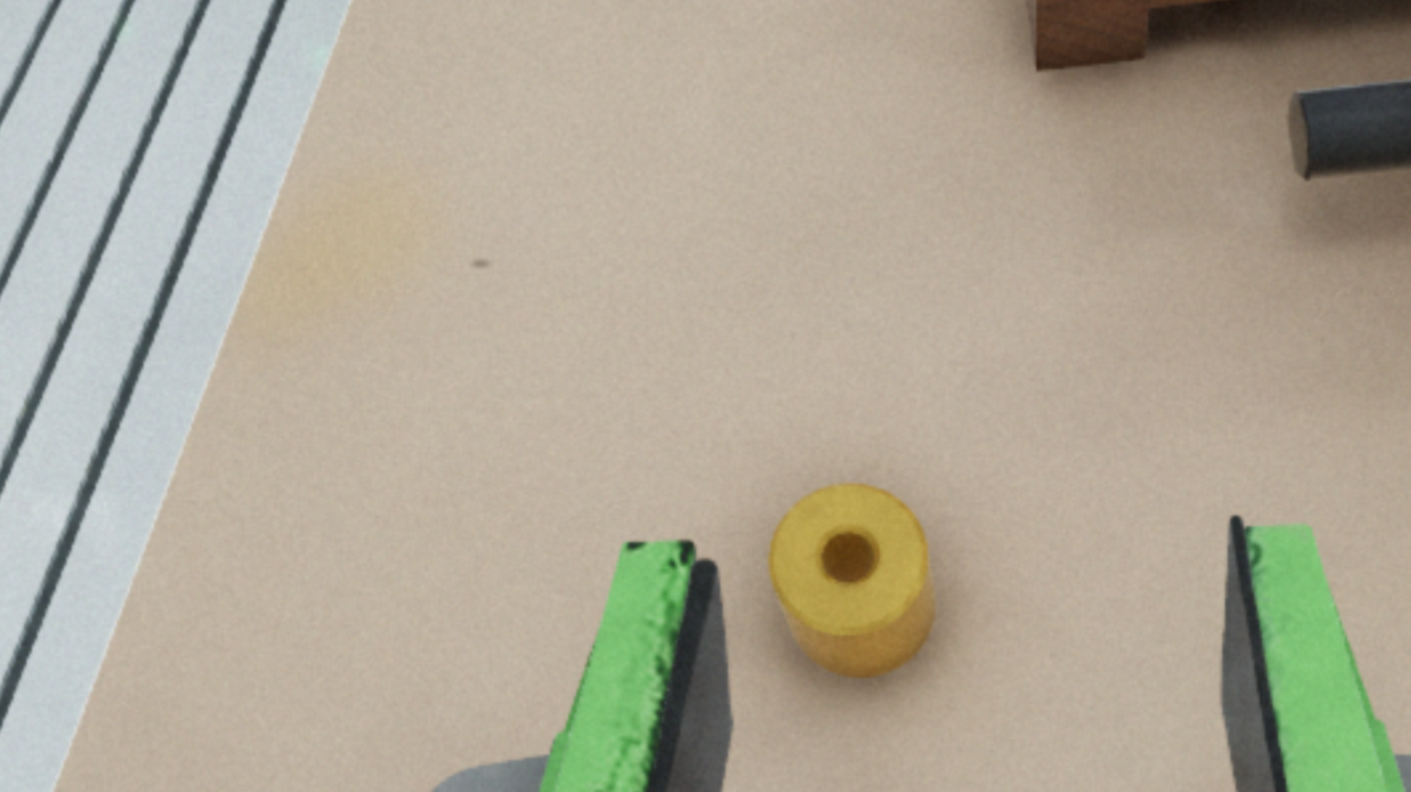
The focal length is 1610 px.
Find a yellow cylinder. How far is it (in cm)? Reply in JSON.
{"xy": [838, 623], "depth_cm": 25.4}
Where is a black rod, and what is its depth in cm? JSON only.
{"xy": [1321, 123], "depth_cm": 27.2}
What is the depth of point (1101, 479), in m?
0.28
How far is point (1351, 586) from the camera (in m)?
0.27
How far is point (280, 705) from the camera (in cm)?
28.8
